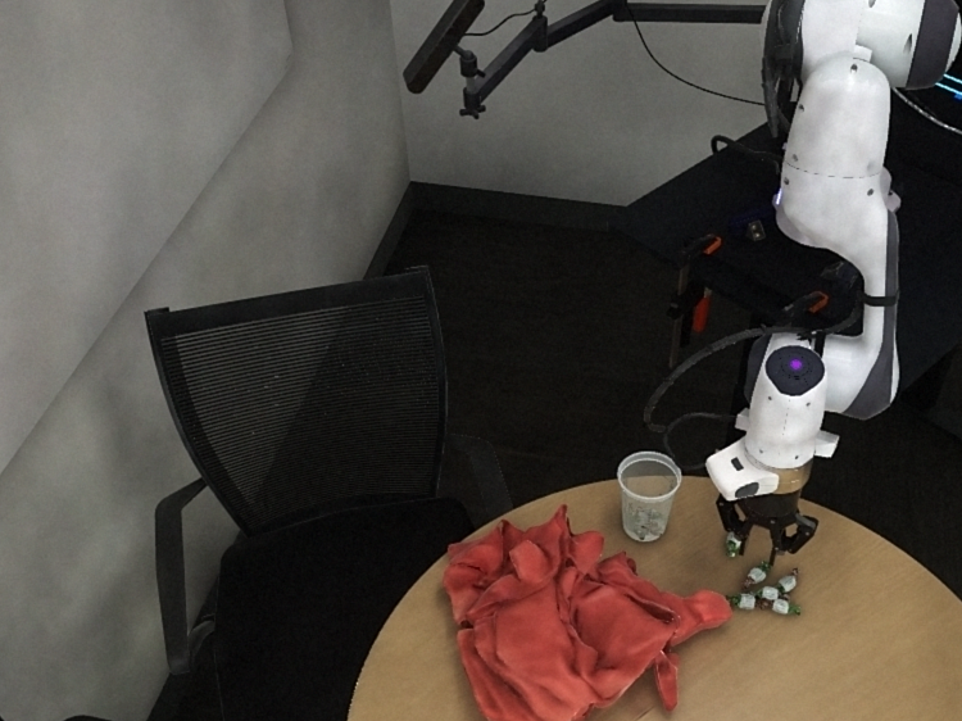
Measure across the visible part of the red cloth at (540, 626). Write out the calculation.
Physical size ~ 29.7 cm
Opposite edges: (459, 646), (673, 594)
Apparent size = sqrt((673 - 459)**2 + (646 - 594)**2) = 220 px
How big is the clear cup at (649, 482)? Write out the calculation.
Physical size ~ 13.6 cm
Opposite edges: (649, 451), (649, 541)
Apparent size = 541 - 451 = 90 px
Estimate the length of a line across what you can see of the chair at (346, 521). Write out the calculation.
Physical size ~ 57.9 cm
Opposite edges: (155, 552), (508, 495)
Apparent size = sqrt((508 - 155)**2 + (552 - 495)**2) = 358 px
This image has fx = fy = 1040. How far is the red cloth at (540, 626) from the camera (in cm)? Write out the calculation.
Distance = focal length * physical size / apparent size = 1040 * 29.7 / 220 = 140.4 cm
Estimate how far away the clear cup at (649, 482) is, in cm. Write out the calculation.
Distance = focal length * physical size / apparent size = 1040 * 13.6 / 90 = 157.2 cm
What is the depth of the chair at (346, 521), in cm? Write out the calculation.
Distance = focal length * physical size / apparent size = 1040 * 57.9 / 358 = 168.2 cm
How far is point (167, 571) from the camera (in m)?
1.658
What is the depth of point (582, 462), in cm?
264.5
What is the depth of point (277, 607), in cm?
177.5
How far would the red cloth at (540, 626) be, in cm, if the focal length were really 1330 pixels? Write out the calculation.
Distance = focal length * physical size / apparent size = 1330 * 29.7 / 220 = 179.6 cm
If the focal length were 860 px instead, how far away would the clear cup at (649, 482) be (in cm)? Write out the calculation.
Distance = focal length * physical size / apparent size = 860 * 13.6 / 90 = 130.0 cm
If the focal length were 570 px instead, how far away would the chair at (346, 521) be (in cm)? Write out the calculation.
Distance = focal length * physical size / apparent size = 570 * 57.9 / 358 = 92.2 cm
